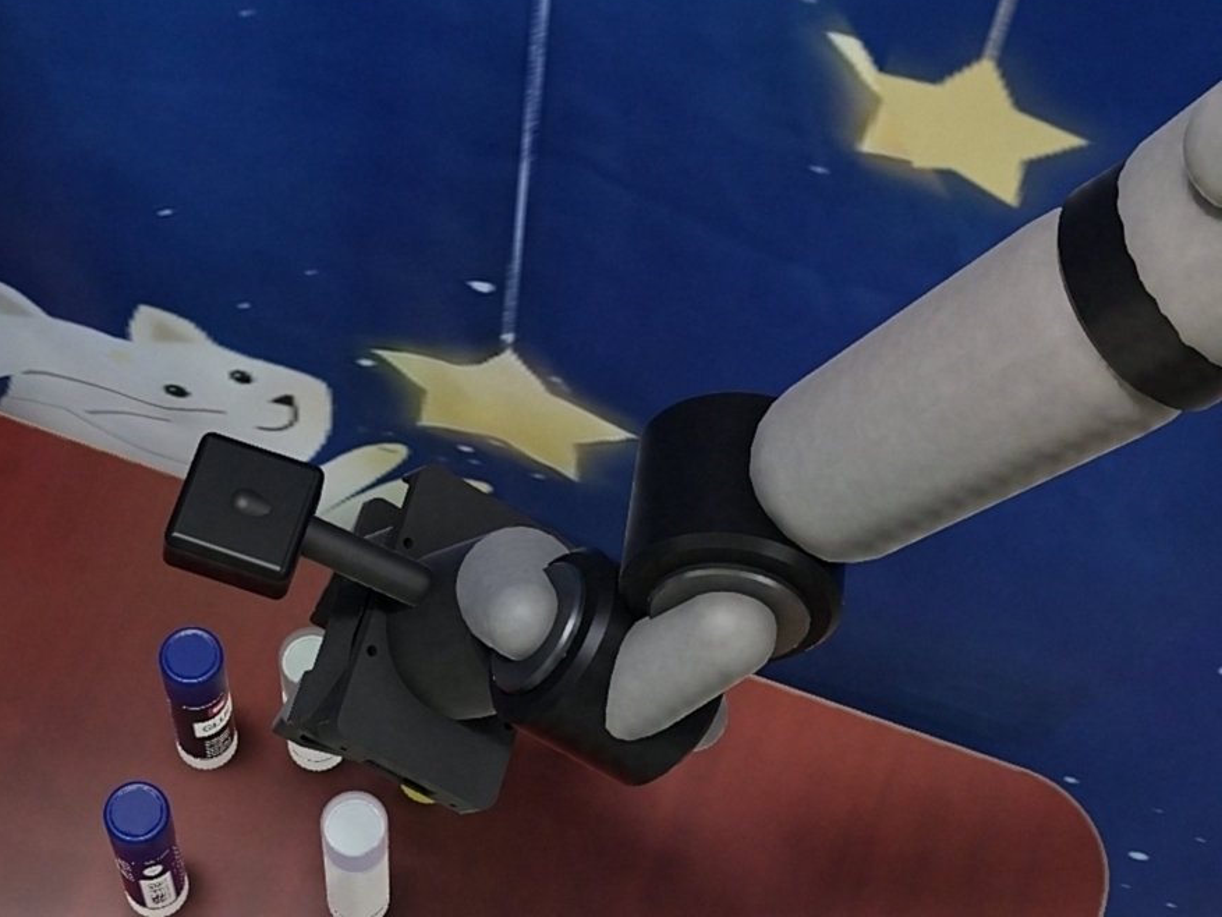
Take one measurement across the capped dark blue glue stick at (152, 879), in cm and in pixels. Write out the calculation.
Actual size ≈ 2.5 cm
Edge pixels: (124, 887), (185, 870)
Apparent size = √((185 - 124)² + (887 - 870)²) = 63 px
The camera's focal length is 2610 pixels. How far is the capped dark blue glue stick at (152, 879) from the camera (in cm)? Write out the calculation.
Distance from the camera = focal length · actual size / apparent size = 2610 · 2.5 / 63 = 103.6 cm
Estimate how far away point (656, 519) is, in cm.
73.4
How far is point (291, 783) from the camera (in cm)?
108.5
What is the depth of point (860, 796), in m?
1.091
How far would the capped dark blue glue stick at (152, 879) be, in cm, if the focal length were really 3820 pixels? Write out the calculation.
Distance from the camera = focal length · actual size / apparent size = 3820 · 2.5 / 63 = 151.6 cm
